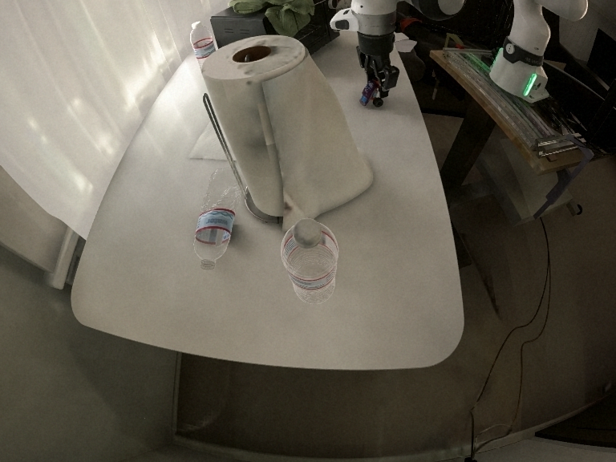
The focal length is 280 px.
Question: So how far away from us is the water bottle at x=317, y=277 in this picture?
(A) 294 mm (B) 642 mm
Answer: (A) 294 mm

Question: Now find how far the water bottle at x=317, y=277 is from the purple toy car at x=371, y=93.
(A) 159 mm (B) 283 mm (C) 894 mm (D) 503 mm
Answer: (D) 503 mm

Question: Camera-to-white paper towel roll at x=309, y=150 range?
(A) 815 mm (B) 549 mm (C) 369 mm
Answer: (C) 369 mm

